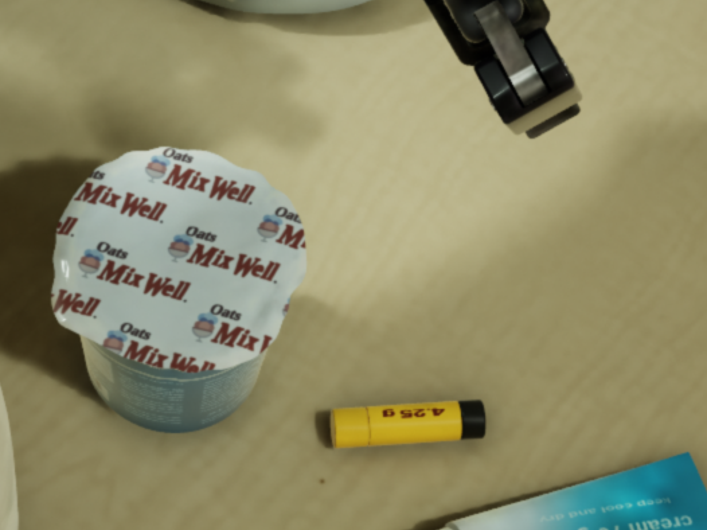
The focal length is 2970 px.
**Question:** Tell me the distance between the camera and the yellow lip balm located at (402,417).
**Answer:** I'd say 119.0 centimetres.

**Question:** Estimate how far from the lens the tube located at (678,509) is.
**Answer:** Looks like 118.8 centimetres.

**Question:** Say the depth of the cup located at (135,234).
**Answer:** 114.3 centimetres or so.

